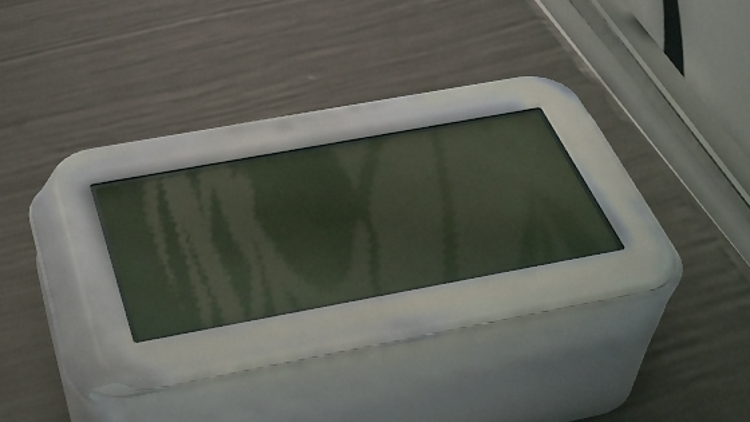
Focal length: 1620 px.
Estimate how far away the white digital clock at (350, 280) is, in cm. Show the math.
Actual size ~ 13.5 cm
Edges: (53, 345), (653, 215)
Apparent size = sqrt((653 - 53)**2 + (345 - 215)**2) = 614 px
Depth = focal length * actual size / apparent size = 1620 * 13.5 / 614 = 35.6 cm
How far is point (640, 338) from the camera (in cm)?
35.7
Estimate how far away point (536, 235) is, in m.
0.358
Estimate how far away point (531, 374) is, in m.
0.355
